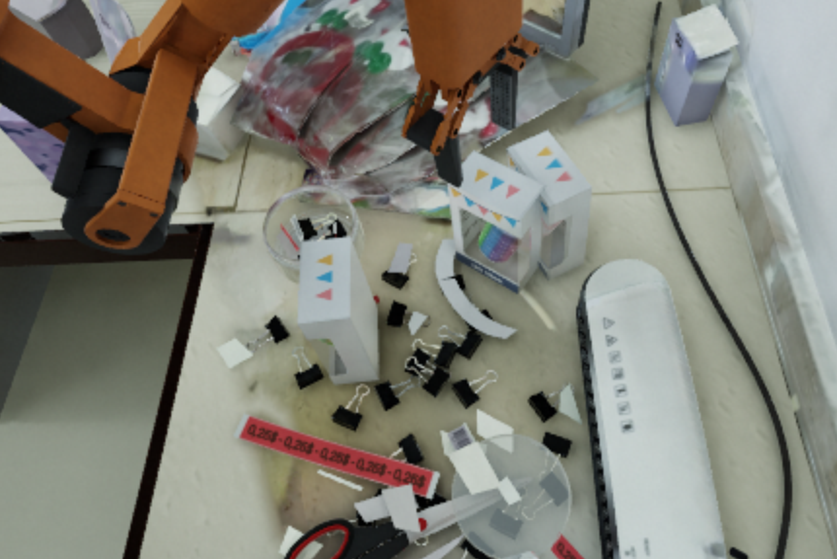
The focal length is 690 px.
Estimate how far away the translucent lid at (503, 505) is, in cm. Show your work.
Physical size: about 10.3 cm
Opposite edges: (469, 540), (554, 454)
Size in pixels = sqrt((554 - 469)^2 + (540 - 454)^2) = 121 px
Distance = focal length * physical size / size in pixels = 690 * 10.3 / 121 = 58.7 cm
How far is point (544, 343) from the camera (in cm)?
68.6
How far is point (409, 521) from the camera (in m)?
0.585
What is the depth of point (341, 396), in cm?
67.1
